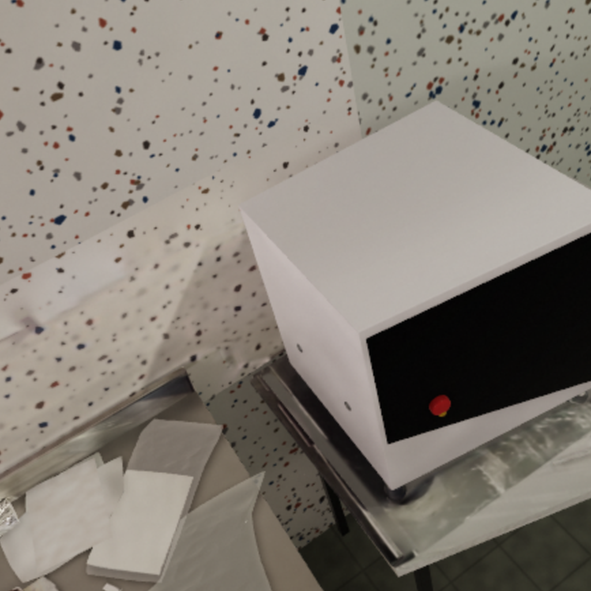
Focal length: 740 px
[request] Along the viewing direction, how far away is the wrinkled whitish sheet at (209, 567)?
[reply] ~141 centimeters
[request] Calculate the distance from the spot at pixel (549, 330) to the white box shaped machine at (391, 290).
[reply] ~36 centimeters
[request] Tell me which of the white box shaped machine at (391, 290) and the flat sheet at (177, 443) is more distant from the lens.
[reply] The flat sheet
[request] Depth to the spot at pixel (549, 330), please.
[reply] ~137 centimeters
